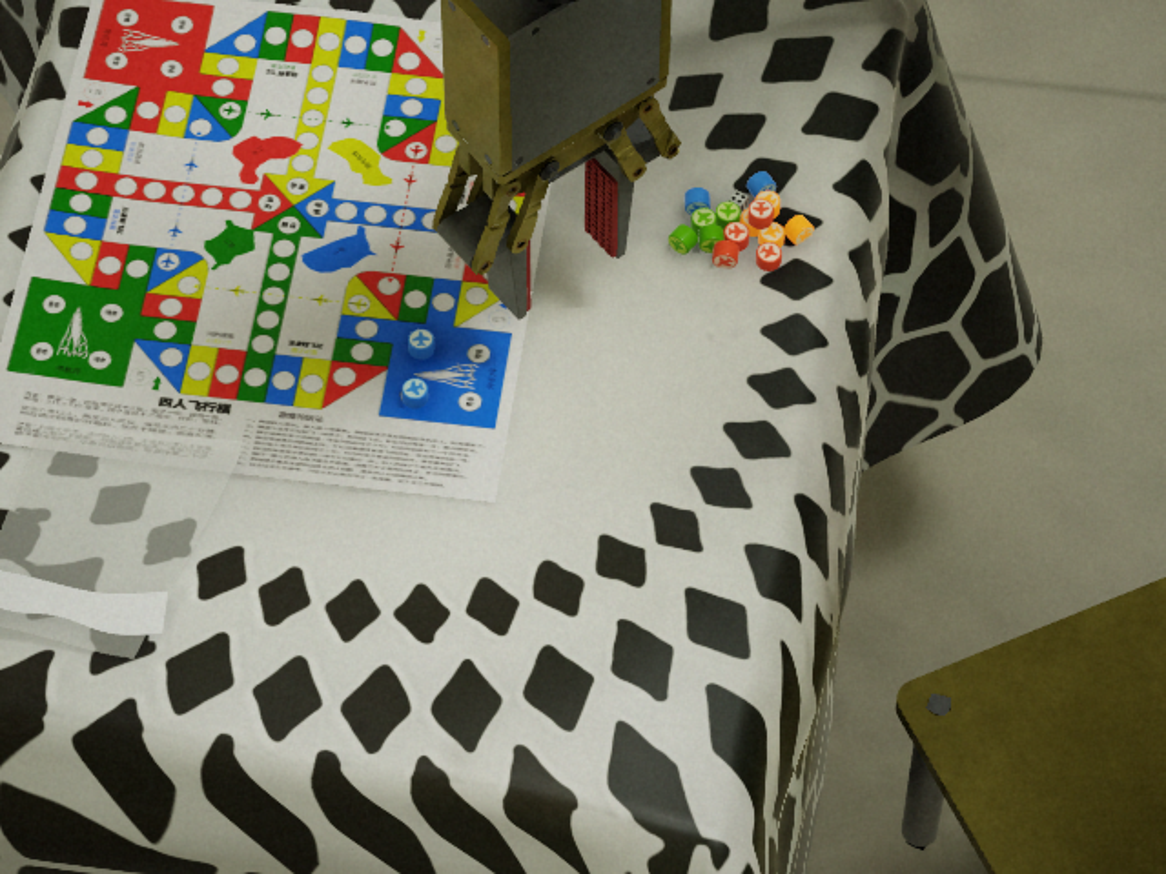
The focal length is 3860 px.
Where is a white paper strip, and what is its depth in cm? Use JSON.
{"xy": [13, 598], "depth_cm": 169.9}
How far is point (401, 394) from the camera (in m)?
1.772
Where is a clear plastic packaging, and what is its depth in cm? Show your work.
Pixel: (97, 512)
Edges: (12, 501), (207, 520)
Apparent size = sqrt((207 - 12)^2 + (520 - 501)^2) = 196 px
Real size: about 8.8 cm
Distance from the camera = focal length * real size / apparent size = 3860 * 8.8 / 196 = 173.3 cm
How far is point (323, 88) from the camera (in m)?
1.871
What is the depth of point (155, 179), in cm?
184.1
